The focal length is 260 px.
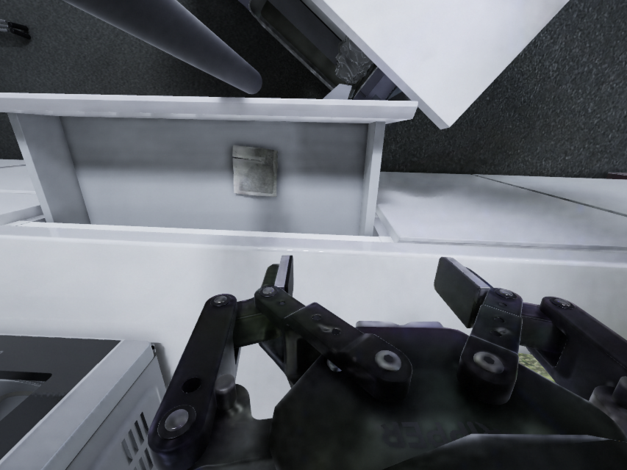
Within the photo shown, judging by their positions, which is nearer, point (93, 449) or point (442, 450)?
point (442, 450)

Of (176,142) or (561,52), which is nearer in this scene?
(176,142)

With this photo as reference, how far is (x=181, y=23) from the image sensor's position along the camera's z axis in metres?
0.173

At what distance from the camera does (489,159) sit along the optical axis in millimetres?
1089

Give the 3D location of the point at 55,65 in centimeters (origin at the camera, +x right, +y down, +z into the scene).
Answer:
(-104.7, -68.8, 105.0)

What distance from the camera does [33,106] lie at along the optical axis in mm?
322

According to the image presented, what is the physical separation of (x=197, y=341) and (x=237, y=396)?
0.021m

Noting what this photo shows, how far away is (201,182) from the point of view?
0.468 m

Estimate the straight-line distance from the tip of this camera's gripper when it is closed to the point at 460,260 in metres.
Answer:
0.182

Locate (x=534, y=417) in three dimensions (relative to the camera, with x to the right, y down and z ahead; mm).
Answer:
(52, 43, 61)

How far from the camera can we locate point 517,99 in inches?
39.62

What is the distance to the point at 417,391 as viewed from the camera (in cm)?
6.8

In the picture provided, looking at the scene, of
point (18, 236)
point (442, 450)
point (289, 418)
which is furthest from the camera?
point (18, 236)

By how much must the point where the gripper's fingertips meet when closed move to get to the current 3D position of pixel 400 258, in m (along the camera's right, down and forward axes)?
(0.068, 0.009, 0.125)

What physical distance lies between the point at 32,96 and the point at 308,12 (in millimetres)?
540

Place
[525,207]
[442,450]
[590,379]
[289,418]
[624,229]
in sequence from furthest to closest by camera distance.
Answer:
1. [525,207]
2. [624,229]
3. [590,379]
4. [289,418]
5. [442,450]

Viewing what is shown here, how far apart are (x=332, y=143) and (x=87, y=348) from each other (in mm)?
444

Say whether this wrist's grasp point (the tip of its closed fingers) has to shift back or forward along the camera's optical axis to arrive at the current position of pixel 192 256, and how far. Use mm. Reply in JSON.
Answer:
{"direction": "forward", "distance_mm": 139}

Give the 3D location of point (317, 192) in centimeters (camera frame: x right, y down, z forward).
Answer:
(0.7, -7.5, 46.4)

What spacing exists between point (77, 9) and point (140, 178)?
1073 mm

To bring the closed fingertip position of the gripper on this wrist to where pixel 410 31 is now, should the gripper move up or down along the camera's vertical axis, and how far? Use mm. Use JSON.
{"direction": "up", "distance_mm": 280}

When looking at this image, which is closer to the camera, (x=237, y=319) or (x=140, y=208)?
(x=237, y=319)

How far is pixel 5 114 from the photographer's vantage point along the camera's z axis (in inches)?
44.45

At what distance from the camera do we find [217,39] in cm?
22.8

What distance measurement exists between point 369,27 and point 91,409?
53.1 cm

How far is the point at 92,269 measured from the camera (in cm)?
32.1

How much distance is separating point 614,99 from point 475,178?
2.228ft
